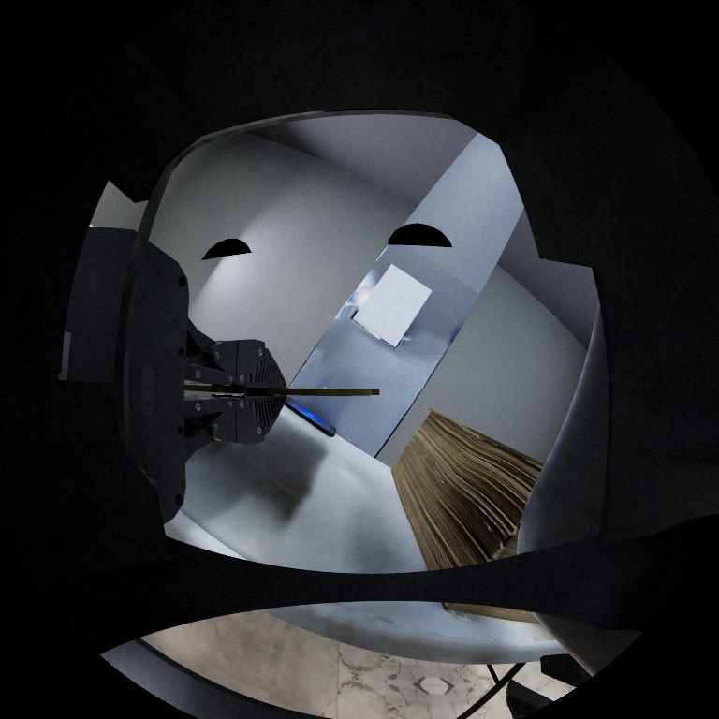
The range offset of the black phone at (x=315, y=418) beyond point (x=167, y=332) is 65.4 cm.
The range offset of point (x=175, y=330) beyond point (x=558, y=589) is 6.0 cm.
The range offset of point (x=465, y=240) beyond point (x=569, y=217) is 78.5 cm.
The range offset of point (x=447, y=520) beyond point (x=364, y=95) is 32.9 cm.
